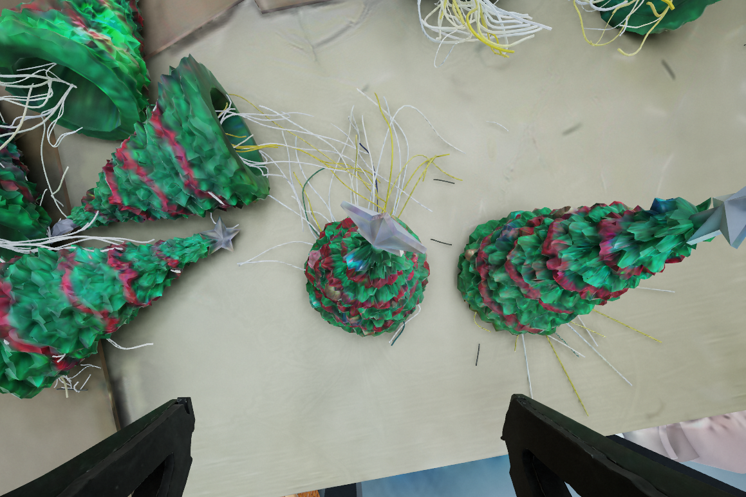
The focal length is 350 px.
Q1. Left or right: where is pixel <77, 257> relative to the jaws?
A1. Left.

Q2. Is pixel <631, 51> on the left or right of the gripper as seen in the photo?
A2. Right.

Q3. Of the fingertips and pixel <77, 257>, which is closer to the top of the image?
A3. Pixel <77, 257>.

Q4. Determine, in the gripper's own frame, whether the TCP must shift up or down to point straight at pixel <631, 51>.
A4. Up.

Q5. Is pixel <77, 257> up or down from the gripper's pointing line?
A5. Down.

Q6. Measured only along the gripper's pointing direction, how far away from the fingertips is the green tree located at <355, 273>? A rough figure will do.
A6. Approx. 9 centimeters.

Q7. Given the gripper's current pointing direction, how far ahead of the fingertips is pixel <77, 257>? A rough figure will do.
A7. Approx. 17 centimeters.

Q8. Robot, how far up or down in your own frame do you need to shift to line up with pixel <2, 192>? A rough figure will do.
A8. 2 centimeters up.

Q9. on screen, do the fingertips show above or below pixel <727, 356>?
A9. Below.

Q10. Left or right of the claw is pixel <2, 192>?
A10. Left.

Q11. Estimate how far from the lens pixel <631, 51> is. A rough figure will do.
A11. Approx. 32 centimeters.

